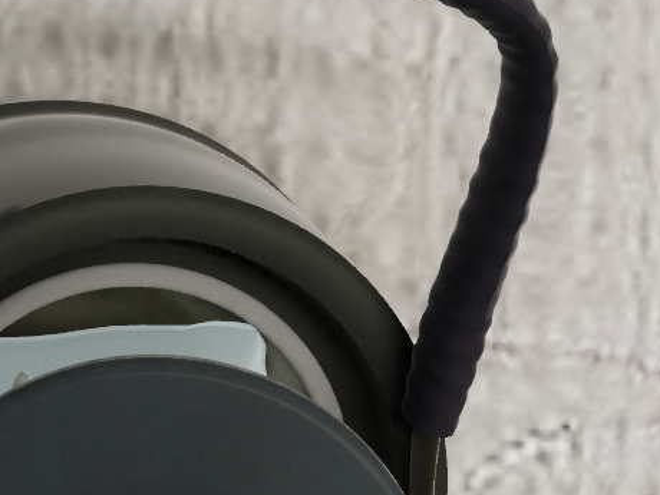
Which one is closer up, point x=577, y=128 or point x=329, y=485? Answer in a sentence.
Answer: Pretty sure it's point x=329, y=485.
Report the depth value at point x=50, y=310. Answer in a sentence.
Answer: It's about 21.9 cm away.
Which is the far one, point x=20, y=426 or point x=406, y=119? Answer in a sentence.
Answer: I'd go with point x=406, y=119.
